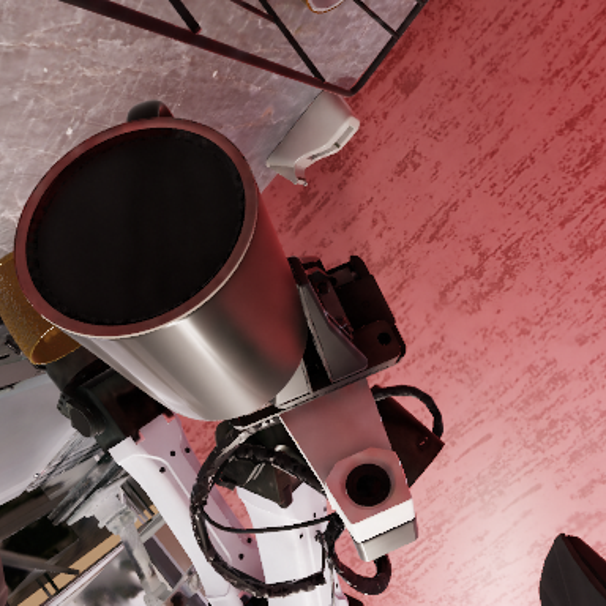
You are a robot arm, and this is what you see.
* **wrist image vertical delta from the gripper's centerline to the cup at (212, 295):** up: 7 millimetres
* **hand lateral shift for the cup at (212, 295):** left: 18 millimetres
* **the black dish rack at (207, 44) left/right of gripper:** left
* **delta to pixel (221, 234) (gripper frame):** left: 17 millimetres, up: 17 millimetres and forward: 100 millimetres
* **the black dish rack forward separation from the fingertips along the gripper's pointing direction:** 213 millimetres
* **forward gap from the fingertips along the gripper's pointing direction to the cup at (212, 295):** 81 millimetres
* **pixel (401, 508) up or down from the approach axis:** down
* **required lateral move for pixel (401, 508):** right
